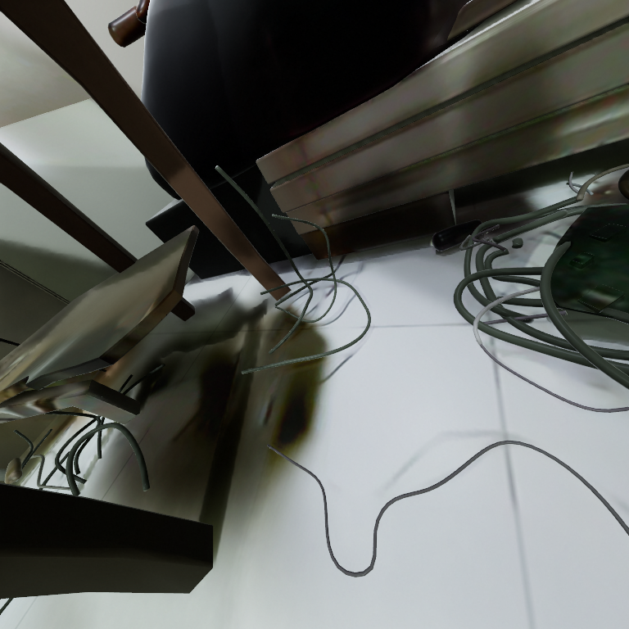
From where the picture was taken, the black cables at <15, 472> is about 38.8 cm away.
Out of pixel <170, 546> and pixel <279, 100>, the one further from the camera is pixel <279, 100>.
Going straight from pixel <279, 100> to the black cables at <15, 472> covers 70.6 cm.
